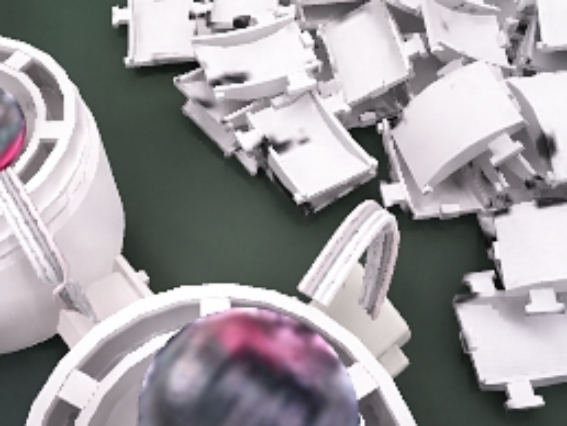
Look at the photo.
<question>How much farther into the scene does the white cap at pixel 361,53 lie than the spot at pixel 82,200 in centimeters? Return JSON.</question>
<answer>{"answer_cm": 5.7}</answer>
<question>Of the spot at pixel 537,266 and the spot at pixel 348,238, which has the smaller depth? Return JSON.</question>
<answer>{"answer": "spot at pixel 348,238"}</answer>
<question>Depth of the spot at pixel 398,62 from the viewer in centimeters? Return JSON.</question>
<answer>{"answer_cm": 17.9}</answer>
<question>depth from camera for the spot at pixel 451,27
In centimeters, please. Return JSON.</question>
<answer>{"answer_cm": 17.8}</answer>
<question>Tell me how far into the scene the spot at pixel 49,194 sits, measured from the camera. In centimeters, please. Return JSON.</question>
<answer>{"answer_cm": 12.1}</answer>
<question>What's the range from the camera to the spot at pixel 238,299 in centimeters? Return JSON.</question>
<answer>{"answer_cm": 10.1}</answer>
